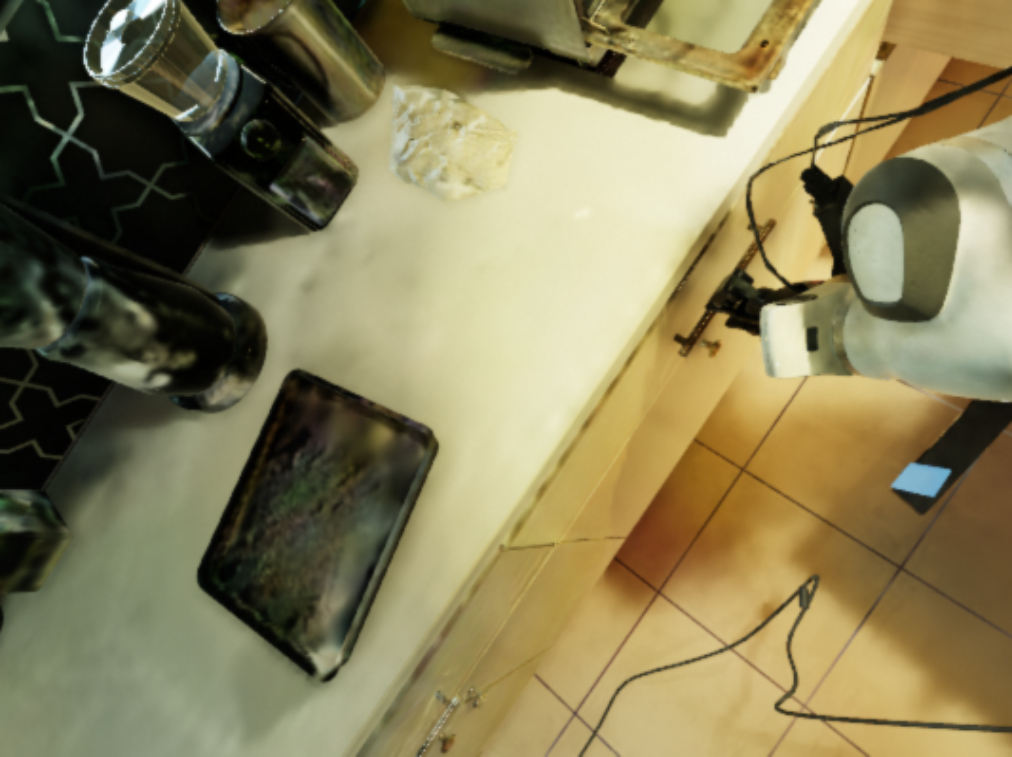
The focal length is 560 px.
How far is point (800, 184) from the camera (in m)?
0.804
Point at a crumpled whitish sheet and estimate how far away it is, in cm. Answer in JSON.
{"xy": [471, 148], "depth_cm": 69.5}
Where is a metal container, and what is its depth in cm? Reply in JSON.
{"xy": [312, 36], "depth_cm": 67.9}
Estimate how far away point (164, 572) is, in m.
0.738
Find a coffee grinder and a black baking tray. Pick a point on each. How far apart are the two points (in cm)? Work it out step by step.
Coffee grinder: at (209, 112), depth ~ 64.5 cm
Black baking tray: at (314, 568), depth ~ 64.9 cm
Offset across the image ~ 53.6 cm
Depth offset = 64.9 - 64.5 = 0.4 cm
Total distance = sqrt(offset across the image**2 + depth offset**2) = sqrt(53.6**2 + 0.4**2) = 53.6 cm
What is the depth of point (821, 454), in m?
1.297
